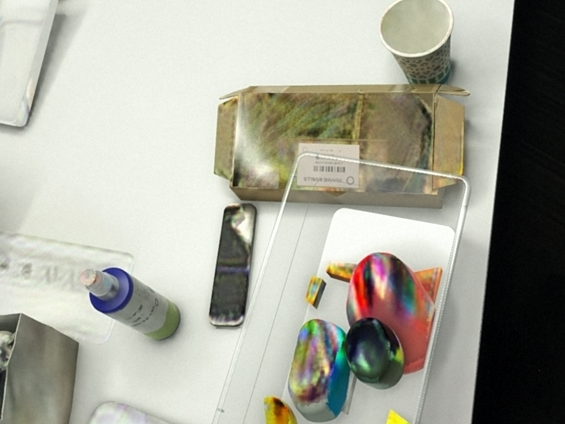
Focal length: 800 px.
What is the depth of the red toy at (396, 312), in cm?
84.7
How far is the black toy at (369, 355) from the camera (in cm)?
85.8
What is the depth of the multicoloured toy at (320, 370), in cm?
84.8
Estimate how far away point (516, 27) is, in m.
1.881
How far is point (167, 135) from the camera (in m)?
1.118
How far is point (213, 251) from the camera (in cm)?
101.5
